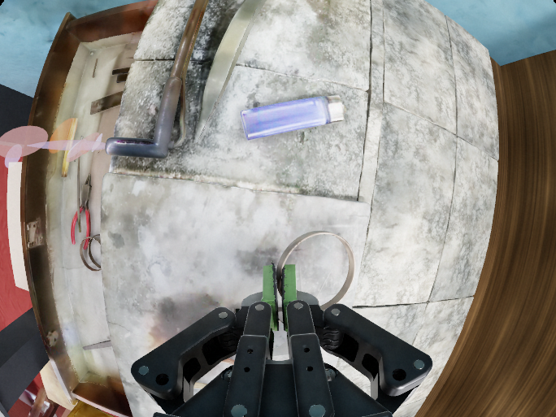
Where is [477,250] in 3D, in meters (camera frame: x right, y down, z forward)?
(0.272, 0.055, 0.246)

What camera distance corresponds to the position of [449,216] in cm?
23.0

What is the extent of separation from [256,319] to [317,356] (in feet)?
0.119

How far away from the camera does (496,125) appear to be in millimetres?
238

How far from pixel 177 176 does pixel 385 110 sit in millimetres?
193

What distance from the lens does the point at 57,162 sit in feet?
0.973

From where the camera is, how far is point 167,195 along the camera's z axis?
0.528 feet

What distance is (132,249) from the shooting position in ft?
0.521

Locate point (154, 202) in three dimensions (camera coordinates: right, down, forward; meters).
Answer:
(-0.090, -0.005, 0.159)

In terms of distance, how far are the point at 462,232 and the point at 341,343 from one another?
23.4 centimetres

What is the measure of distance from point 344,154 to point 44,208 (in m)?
0.467

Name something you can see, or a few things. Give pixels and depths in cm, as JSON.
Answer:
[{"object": "red-handled pliers", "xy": [84, 193], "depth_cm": 32.0}, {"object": "blue lighter", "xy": [280, 122], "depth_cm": 17.2}, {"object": "flat brown bar", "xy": [98, 102], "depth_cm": 31.3}, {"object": "brown ring", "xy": [284, 255], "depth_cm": 15.4}]

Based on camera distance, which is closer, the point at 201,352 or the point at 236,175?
the point at 201,352

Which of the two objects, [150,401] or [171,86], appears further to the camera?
[150,401]

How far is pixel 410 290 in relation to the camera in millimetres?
225

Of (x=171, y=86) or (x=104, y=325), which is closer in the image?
(x=171, y=86)

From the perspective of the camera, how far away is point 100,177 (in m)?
0.329

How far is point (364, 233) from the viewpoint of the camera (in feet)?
0.630
